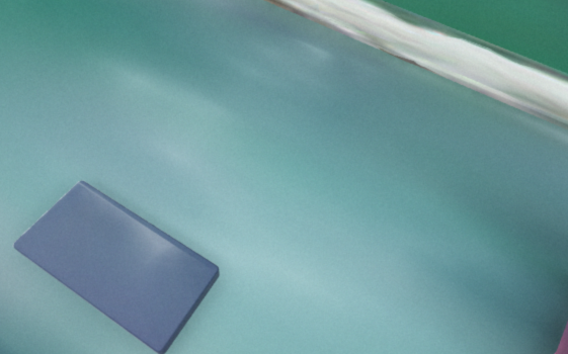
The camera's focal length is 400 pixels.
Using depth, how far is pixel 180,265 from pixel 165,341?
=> approximately 3.0 centimetres
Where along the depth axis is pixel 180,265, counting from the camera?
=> approximately 16.5 centimetres
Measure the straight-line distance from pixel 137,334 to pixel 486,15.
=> approximately 34.2 centimetres
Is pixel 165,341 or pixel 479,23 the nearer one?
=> pixel 165,341
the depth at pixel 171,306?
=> approximately 15.6 centimetres
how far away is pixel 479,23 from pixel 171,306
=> approximately 31.2 centimetres
